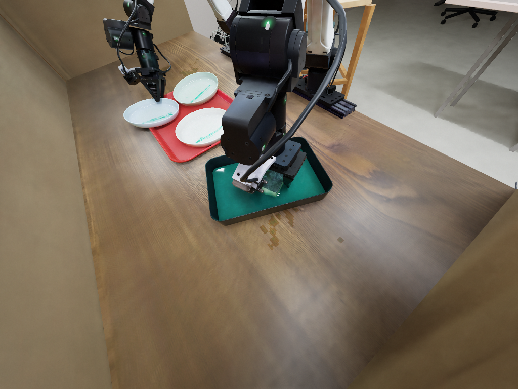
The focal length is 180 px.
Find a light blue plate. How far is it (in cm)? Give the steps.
Location: (155, 116)
Endpoints: (124, 112), (178, 112)
Size in pixels = 178 - 124 = 54 px
Real size ≈ 18.9 cm
Depth = focal length · real size / size in pixels = 180 · 18.9 / 54 = 63.0 cm
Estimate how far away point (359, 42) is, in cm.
101.3
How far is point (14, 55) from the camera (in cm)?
62.5
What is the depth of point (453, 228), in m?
0.345
